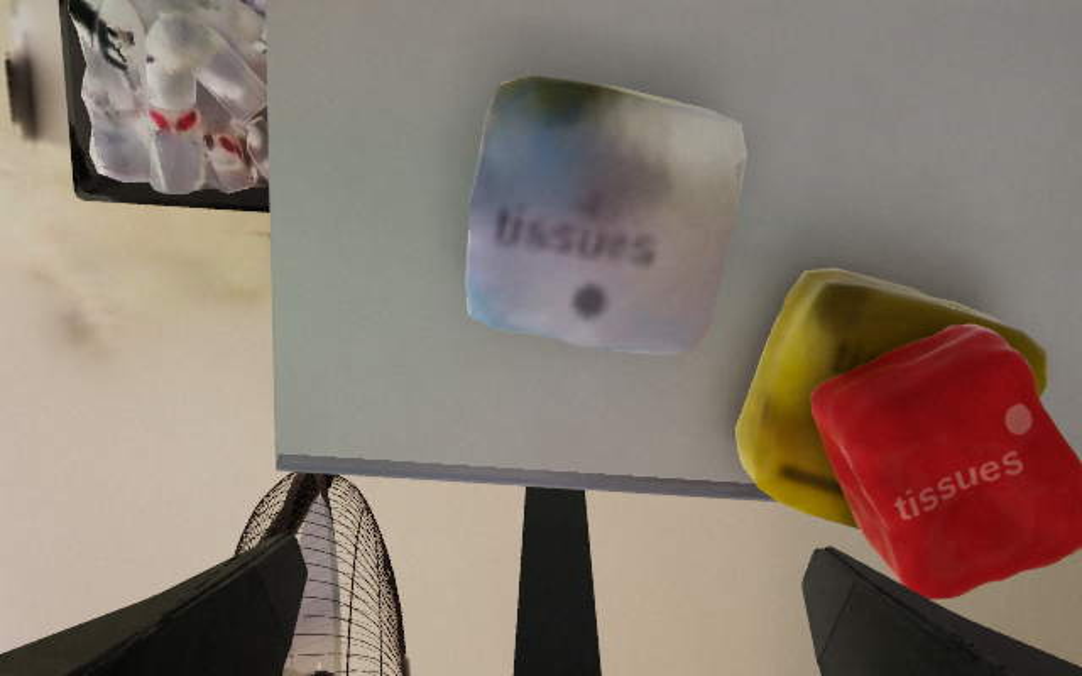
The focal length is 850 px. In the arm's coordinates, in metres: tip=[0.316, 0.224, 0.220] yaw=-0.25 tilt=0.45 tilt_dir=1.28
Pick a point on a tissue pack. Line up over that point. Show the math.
Tissue pack: at (572, 252)
Where the gripper would land: (550, 283)
Gap right in the image ≈ 0.008 m
Gap up in the image ≈ 0.012 m
Image right, in the arm's axes = (cos(yaw), sin(yaw)) = (cos(-0.25), sin(-0.25)) = (0.969, -0.247)
Image up, in the arm's axes = (-sin(yaw), cos(yaw)) = (0.247, 0.969)
Move = gap right × image right + gap up × image up = 0.008 × (0.969, -0.247) + 0.012 × (0.247, 0.969) = (0.011, 0.010) m
Target = tip + move = (0.316, 0.224) + (0.011, 0.010) = (0.327, 0.234) m
Distance to move = √(0.011² + 0.010²) = 0.015 m
Lined up to begin with (within 0.02 m)? 0.015 < 0.02, so yes
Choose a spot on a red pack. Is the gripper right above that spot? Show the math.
Red pack: at (978, 425)
Where the gripper would land: (550, 283)
Gap right in the image ≈ 0.146 m
Gap up in the image ≈ -0.035 m
Image right, in the arm's axes = (cos(yaw), sin(yaw)) = (cos(-0.25), sin(-0.25)) = (0.969, -0.247)
Image up, in the arm's axes = (-sin(yaw), cos(yaw)) = (0.247, 0.969)
Move = gap right × image right + gap up × image up = 0.146 × (0.969, -0.247) + (-0.035) × (0.247, 0.969) = (0.133, -0.070) m
Target = tip + move = (0.316, 0.224) + (0.133, -0.070) = (0.449, 0.154) m
Distance to move = √(0.133² + (-0.070)²) = 0.150 m
Lined up (within 0.02 m)? 0.150 ≥ 0.02, so no
